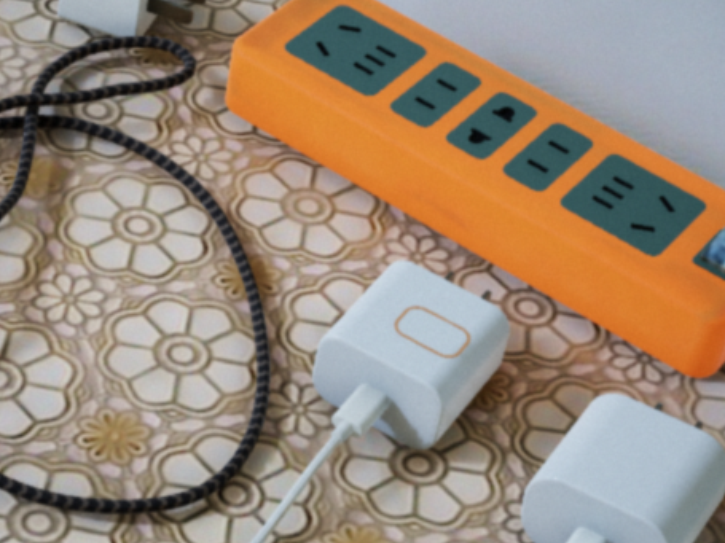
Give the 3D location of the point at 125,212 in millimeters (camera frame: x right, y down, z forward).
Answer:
(-74, -18, 763)

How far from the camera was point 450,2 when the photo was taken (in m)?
0.86

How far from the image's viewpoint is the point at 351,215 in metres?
0.78

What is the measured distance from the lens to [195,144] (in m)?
0.79

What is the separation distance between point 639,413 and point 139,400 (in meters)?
0.14

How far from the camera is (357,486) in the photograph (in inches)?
27.36

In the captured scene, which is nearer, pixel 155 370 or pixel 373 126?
pixel 155 370

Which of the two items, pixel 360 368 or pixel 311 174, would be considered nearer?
pixel 360 368

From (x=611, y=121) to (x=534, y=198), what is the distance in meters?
0.10

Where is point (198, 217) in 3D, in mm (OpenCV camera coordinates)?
(-51, -17, 767)

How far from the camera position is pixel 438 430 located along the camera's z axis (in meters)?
0.70

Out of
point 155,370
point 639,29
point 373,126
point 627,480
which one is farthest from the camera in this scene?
point 639,29

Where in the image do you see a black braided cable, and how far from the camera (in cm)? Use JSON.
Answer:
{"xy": [42, 99], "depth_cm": 77.7}

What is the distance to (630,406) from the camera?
69.0cm

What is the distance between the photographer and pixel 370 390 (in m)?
0.70

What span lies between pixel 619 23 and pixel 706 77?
1.36 inches

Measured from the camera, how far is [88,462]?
0.69 meters

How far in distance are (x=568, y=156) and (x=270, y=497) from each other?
15.9 cm

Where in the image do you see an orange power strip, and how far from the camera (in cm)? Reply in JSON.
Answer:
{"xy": [690, 239], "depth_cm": 75.2}

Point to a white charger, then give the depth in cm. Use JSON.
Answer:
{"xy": [392, 375], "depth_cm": 69.5}
